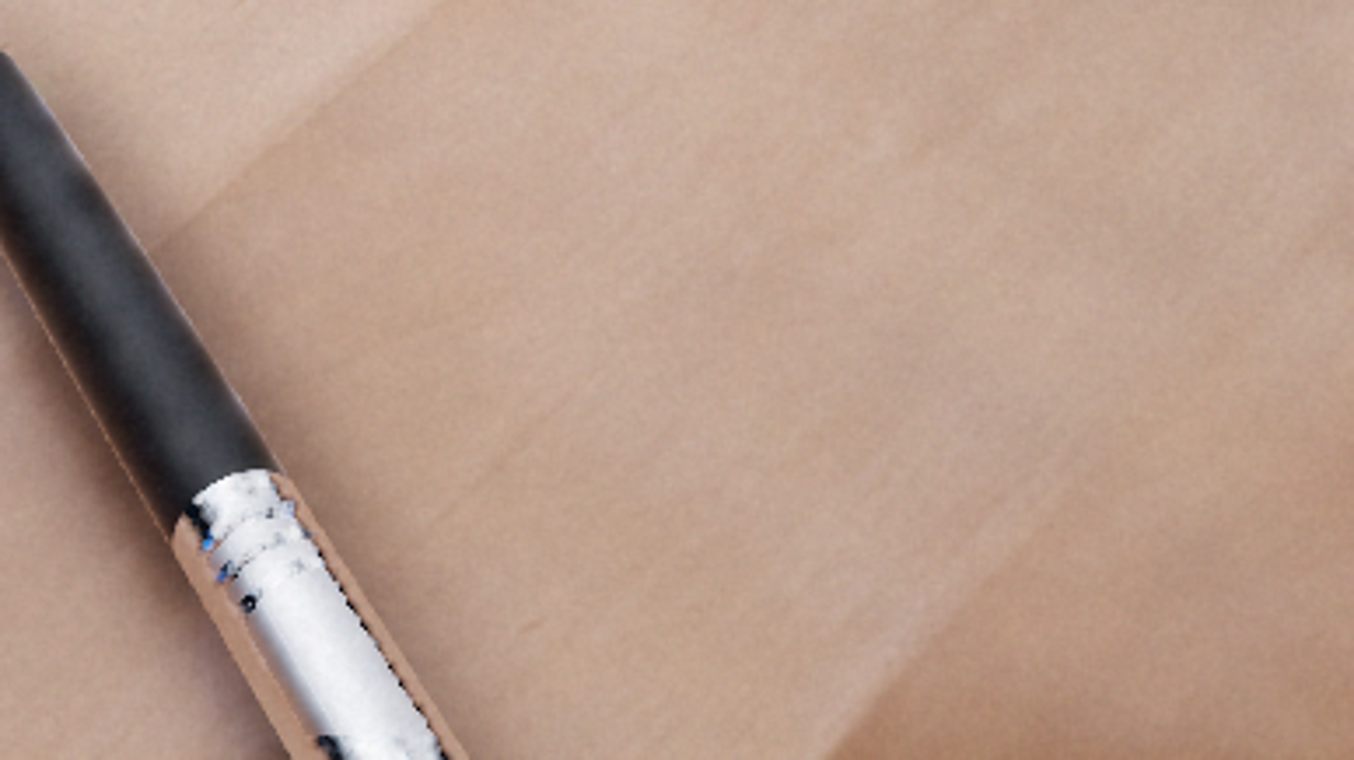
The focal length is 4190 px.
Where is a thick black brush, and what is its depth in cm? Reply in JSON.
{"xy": [152, 418], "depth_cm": 39.7}
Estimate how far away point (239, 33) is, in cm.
45.5
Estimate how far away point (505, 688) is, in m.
0.391
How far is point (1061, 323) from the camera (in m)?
0.424
